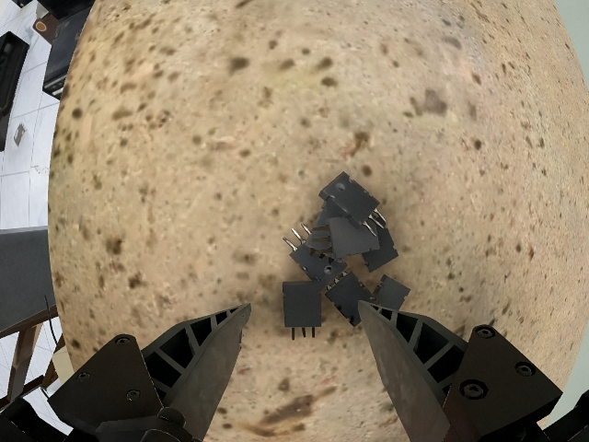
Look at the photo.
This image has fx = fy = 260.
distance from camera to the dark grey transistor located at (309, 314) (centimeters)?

roughly 13.0 cm

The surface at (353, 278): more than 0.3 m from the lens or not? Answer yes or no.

no

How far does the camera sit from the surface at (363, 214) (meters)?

roughly 0.123 m

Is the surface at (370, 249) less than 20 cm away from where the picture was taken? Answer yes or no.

yes

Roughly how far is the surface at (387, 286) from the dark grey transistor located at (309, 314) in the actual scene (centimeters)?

roughly 4.6 cm

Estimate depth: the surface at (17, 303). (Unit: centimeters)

roughly 18.8 cm

